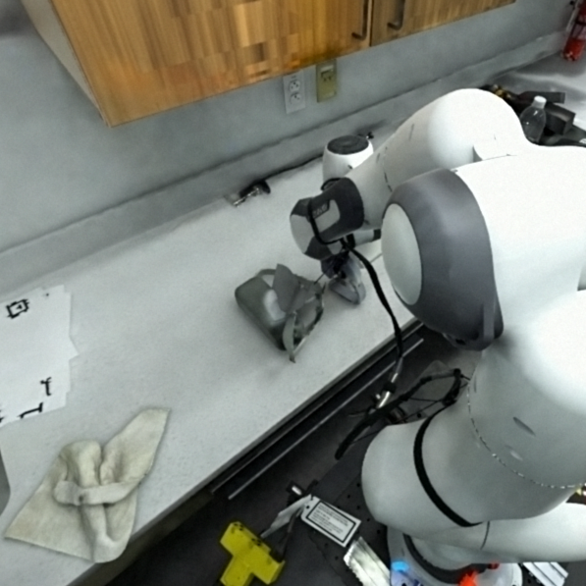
Q: Distance of the fire extinguisher at pixel <580, 27> from the lens?
A: 150.3 cm
Q: Depth ordering question: the cream cloth towel at pixel <95, 523> in front of the white paper sheets at pixel <28, 364> relative to the camera? Write 1 for yes and 0 for no.
A: 1
Q: Tell me how far into the scene the point at <358, 222> sits, measured from the camera.
A: 46.2 cm
Q: For the log: distance between the white paper sheets at pixel <28, 364> and the cream cloth towel at pixel <95, 523>?
A: 37.0 cm
Q: How far into the scene is the point at <194, 277>, counting from the camera?
A: 107.4 cm
Q: Give the depth of the point at <233, 573> relative to the camera.
A: 76.5 cm
Q: Give me the depth of the point at <413, 512>.
A: 43.3 cm
Q: what depth is the point at <169, 254> at
A: 112.2 cm
